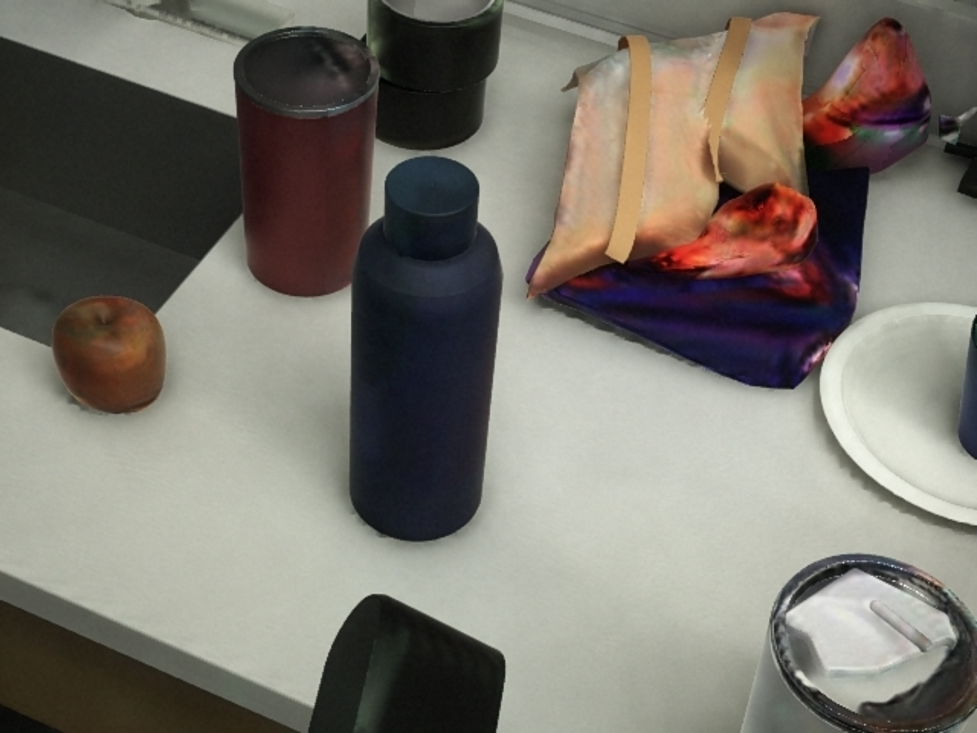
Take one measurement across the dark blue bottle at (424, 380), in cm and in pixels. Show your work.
Real size ≈ 7.1 cm
Edges: (351, 377), (492, 384)
Size in the image = √((492 - 351)² + (384 - 377)²) = 141 px
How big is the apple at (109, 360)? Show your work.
Real size ≈ 6.7 cm
Edges: (109, 296), (109, 413)
Size in the image = 413 - 296 = 117 px
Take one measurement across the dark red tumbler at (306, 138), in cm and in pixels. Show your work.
Real size ≈ 16.4 cm
Edges: (306, 26), (306, 297)
Size in the image = 297 - 26 = 271 px
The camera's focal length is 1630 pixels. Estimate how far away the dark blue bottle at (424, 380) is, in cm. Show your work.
Depth = focal length × real size / size in the image = 1630 × 7.1 / 141 = 82.1 cm
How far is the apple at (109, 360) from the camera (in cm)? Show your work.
Depth = focal length × real size / size in the image = 1630 × 6.7 / 117 = 93.3 cm
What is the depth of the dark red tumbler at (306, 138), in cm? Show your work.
Depth = focal length × real size / size in the image = 1630 × 16.4 / 271 = 98.6 cm
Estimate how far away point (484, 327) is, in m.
0.780
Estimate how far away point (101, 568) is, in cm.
85.2
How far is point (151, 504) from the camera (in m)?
0.884
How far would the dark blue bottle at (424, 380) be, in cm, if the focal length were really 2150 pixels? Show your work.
Depth = focal length × real size / size in the image = 2150 × 7.1 / 141 = 108.3 cm
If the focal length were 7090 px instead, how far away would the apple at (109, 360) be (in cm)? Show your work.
Depth = focal length × real size / size in the image = 7090 × 6.7 / 117 = 406.0 cm
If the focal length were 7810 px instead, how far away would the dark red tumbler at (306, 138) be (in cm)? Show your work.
Depth = focal length × real size / size in the image = 7810 × 16.4 / 271 = 472.6 cm
